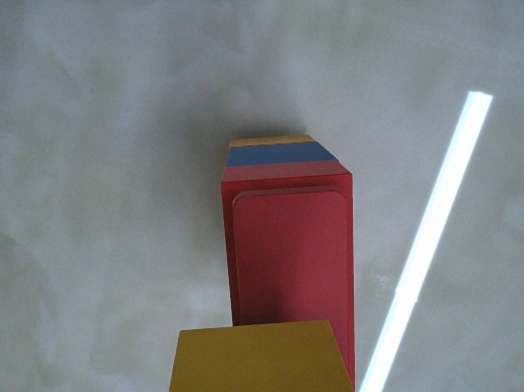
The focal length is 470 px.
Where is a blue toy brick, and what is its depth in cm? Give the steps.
Pixel: (306, 149)
Edges: (228, 156), (329, 151)
Apparent size = sqrt((329 - 228)**2 + (156 - 151)**2) = 101 px
Real size ~ 3.2 cm
Depth = focal length * real size / apparent size = 470 * 3.2 / 101 = 14.9 cm
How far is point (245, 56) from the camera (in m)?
0.180
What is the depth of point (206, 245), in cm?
19.9
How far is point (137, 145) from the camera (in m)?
0.188
